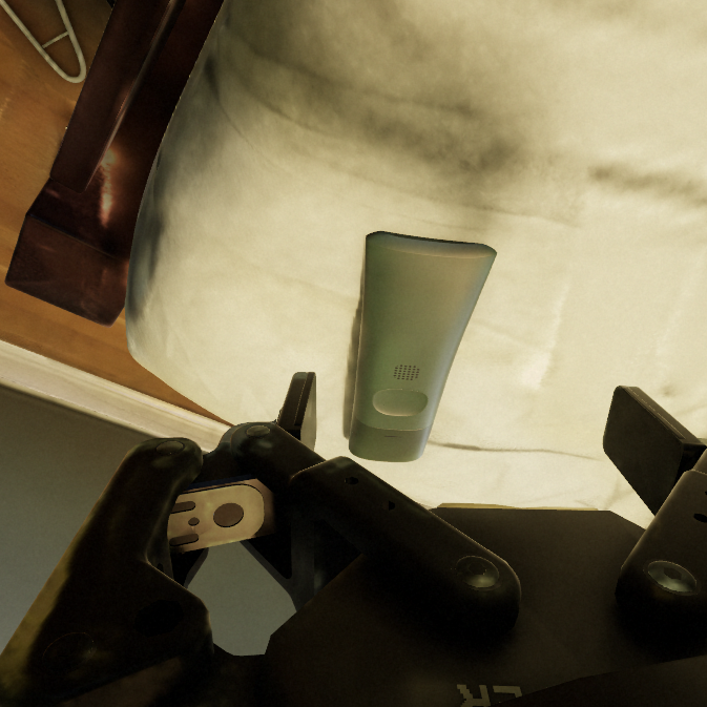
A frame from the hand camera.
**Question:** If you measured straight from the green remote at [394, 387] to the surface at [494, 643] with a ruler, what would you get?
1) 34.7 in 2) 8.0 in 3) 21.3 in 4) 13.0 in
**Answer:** 2

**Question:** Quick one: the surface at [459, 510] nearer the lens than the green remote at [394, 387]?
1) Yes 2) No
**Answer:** 1

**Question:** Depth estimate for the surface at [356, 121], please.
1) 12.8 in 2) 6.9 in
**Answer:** 2

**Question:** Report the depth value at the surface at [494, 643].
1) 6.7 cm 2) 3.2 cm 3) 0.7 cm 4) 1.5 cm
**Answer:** 1

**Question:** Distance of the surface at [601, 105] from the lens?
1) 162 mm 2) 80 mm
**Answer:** 1

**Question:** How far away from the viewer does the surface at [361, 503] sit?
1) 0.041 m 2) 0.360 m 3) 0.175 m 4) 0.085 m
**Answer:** 4

